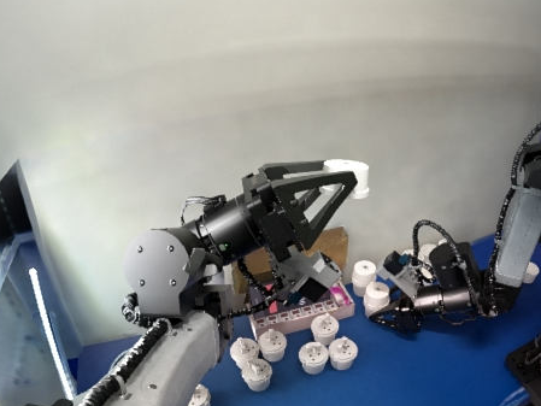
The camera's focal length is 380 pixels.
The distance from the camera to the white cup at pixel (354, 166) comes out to 0.36 m.
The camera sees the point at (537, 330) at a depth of 0.61 m.
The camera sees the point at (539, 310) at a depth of 0.66 m.
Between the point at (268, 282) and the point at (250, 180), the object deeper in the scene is the point at (268, 282).
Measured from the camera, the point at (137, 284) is 0.28 m away.
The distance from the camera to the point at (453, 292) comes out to 0.58 m.
